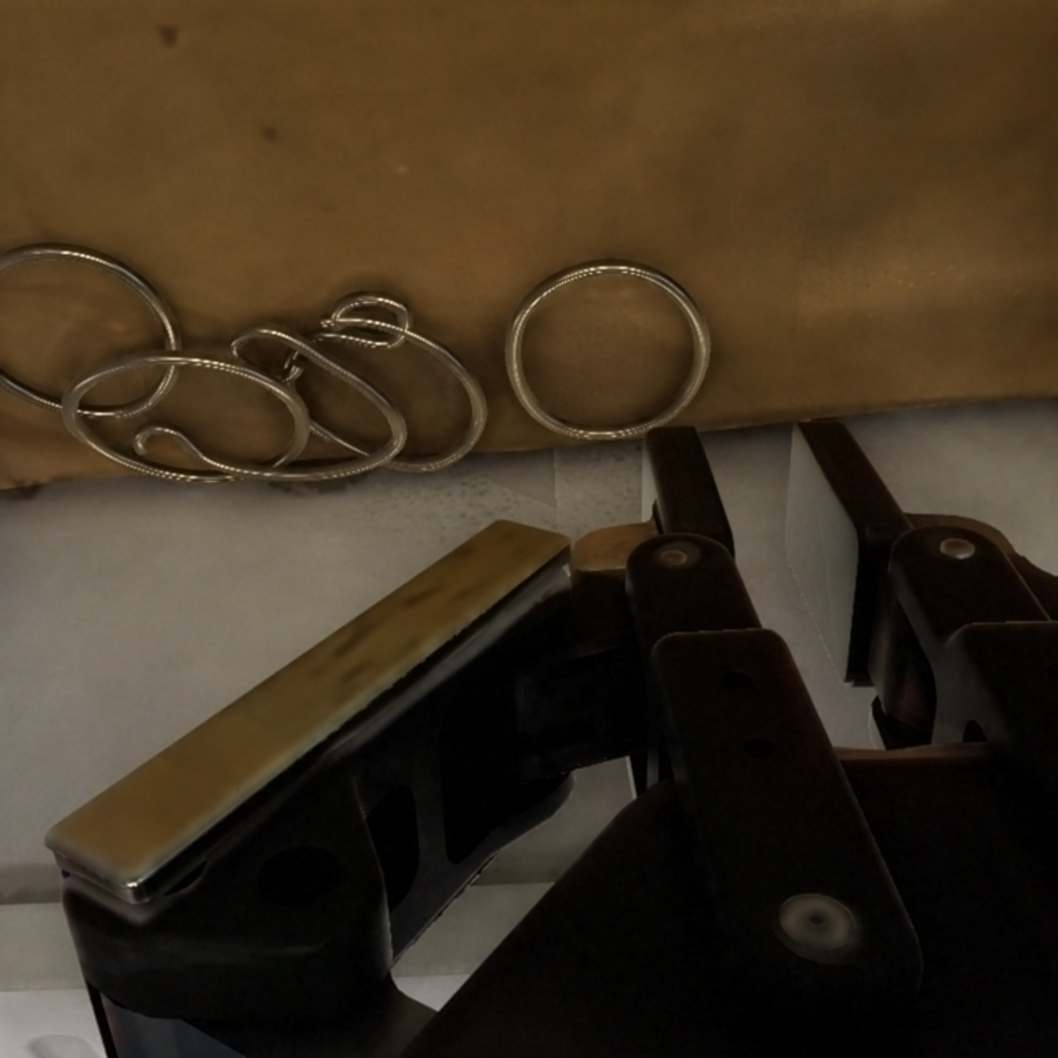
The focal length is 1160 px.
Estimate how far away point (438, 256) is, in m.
0.183
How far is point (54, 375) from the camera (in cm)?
19.2
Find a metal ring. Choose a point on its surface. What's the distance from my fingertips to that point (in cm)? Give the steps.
Where the fingertips would meet: pixel (742, 478), depth ≈ 17.0 cm
Metal ring: pixel (634, 269), depth ≈ 18.1 cm
Ahead = object depth − fingertip depth = 18.1 − 17.0 = 1.1 cm
Right of the fingertips ≈ -1.5 cm
Down from the fingertips ≈ -3.3 cm
Straight-line distance = √(ahead² + right² + down²) = √(1.1² + (-1.5)² + (-3.3)²) = 3.8 cm
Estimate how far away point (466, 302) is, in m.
0.189
